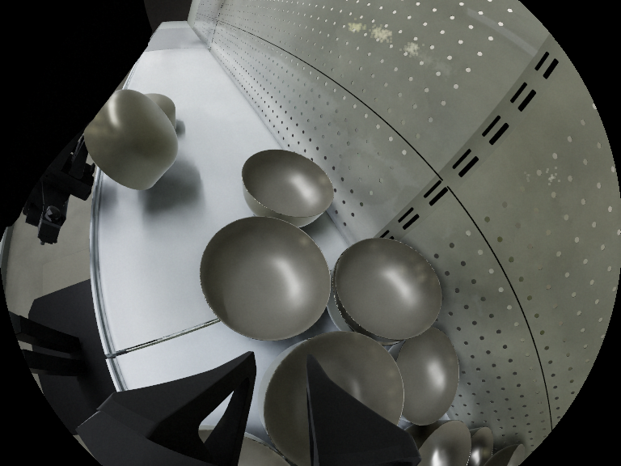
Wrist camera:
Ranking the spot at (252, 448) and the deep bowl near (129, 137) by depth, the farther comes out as the deep bowl near (129, 137).
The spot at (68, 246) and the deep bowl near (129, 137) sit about 1420 millimetres from each other.
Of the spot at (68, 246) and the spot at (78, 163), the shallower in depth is the spot at (78, 163).
